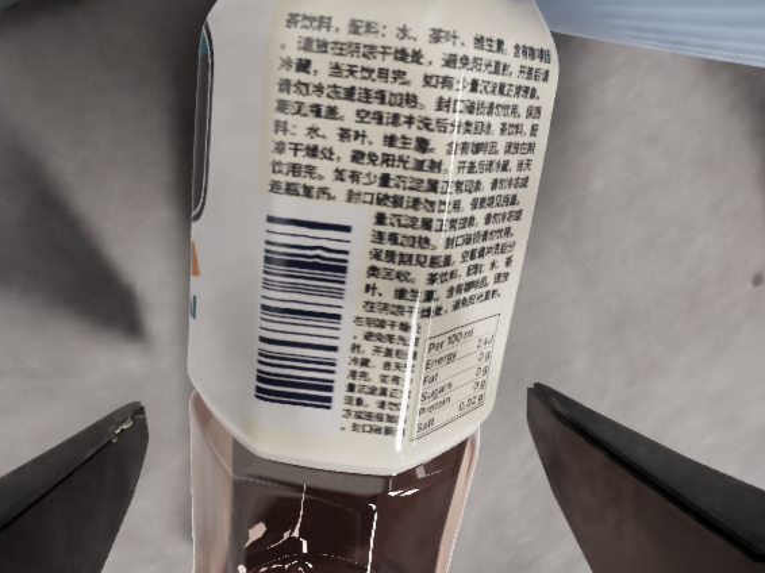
Prompt: Going 3 inches along the direction the fingers point: short of the spot at pixel 699,262 still? Yes or no?
Response: no

Prompt: Hey, is the spot at pixel 684,381 within 3 inches of your fingertips right now? Yes or no?
Response: no

Prompt: Give the up/down error between the gripper's forward axis and the spot at pixel 699,262, measured in the wrist camera view.
Response: up: 0.8 inches

Prompt: side-to-side offset of the spot at pixel 99,85 from fingertips
Response: left: 2.1 inches

Prompt: Please report the left/right offset of the spot at pixel 699,262 from the gripper.
Response: right: 4.5 inches

